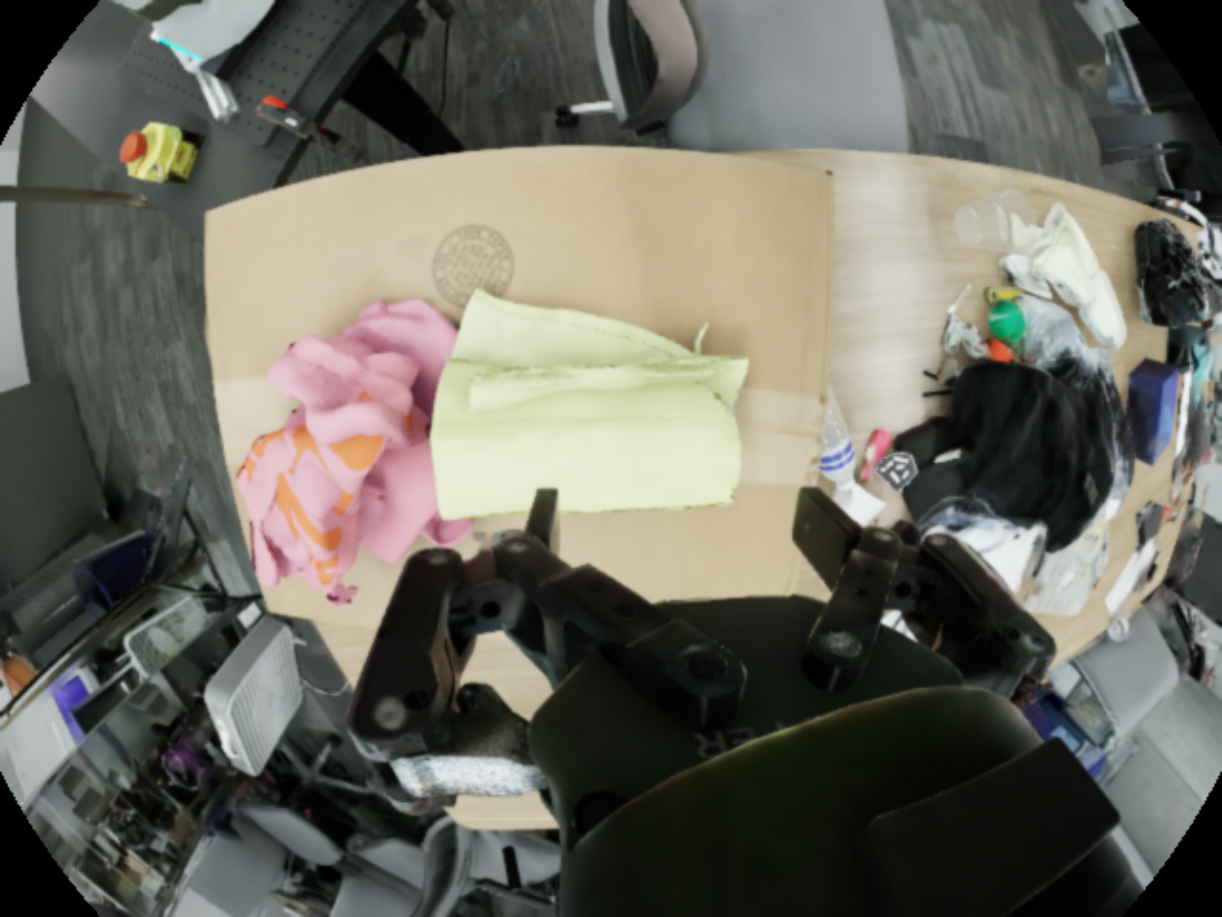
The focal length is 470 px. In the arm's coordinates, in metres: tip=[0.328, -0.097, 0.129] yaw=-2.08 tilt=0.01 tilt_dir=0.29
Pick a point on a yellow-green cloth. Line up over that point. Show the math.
Yellow-green cloth: at (592, 413)
Where the gripper would land: (657, 450)
Gap right in the picture ~ -0.031 m
Gap up in the picture ~ 0.016 m
Picture right, in the arm's axes = (cos(yaw), sin(yaw)) = (cos(-2.08), sin(-2.08)) = (-0.487, -0.873)
Picture up, in the arm's axes = (-sin(yaw), cos(yaw)) = (0.873, -0.487)
Move = gap right * picture right + gap up * picture up = -0.031 * (-0.487, -0.873) + 0.016 * (0.873, -0.487) = (0.029, 0.019) m
Target = tip + move = (0.328, -0.097) + (0.029, 0.019) = (0.357, -0.078) m
Length of the move = sqrt(0.029**2 + 0.019**2) = 0.035 m
Lined up to begin with (within 0.02 m)? 0.035 >= 0.02, so no
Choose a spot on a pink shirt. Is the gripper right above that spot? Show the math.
Pink shirt: at (363, 423)
Where the gripper would land: (657, 450)
Gap right in the picture ~ -0.148 m
Gap up in the picture ~ 0.017 m
Picture right, in the arm's axes = (cos(yaw), sin(yaw)) = (cos(-2.08), sin(-2.08)) = (-0.487, -0.873)
Picture up, in the arm's axes = (-sin(yaw), cos(yaw)) = (0.873, -0.487)
Move = gap right * picture right + gap up * picture up = -0.148 * (-0.487, -0.873) + 0.017 * (0.873, -0.487) = (0.087, 0.121) m
Target = tip + move = (0.328, -0.097) + (0.087, 0.121) = (0.415, 0.024) m
Length of the move = sqrt(0.087**2 + 0.121**2) = 0.149 m
Lined up (within 0.02 m)? 0.149 >= 0.02, so no
